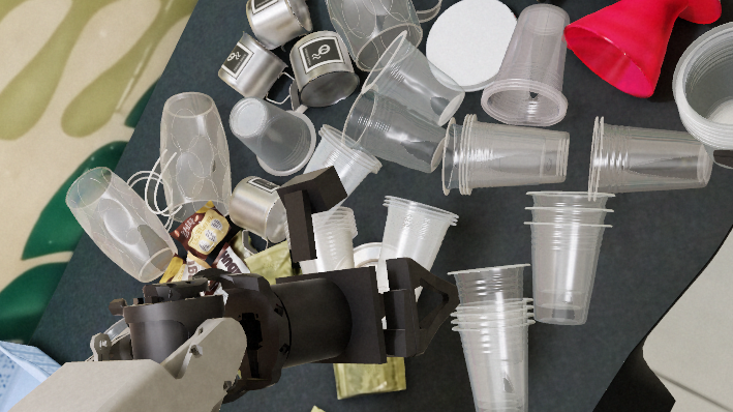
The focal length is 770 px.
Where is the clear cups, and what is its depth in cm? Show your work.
Location: (509, 92)
Opposite edges: (523, 125), (526, 7)
Apparent span = √((526 − 523)² + (125 − 7)²) = 118 px
True span ≈ 9.9 cm
Depth = focal length × true span / apparent span = 770 × 9.9 / 118 = 64.6 cm
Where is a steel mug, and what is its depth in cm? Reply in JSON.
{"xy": [280, 22], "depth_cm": 76.6}
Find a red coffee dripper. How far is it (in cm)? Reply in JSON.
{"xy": [627, 45], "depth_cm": 57.7}
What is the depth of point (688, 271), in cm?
61.1
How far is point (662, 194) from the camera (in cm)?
62.7
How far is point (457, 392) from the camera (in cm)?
68.3
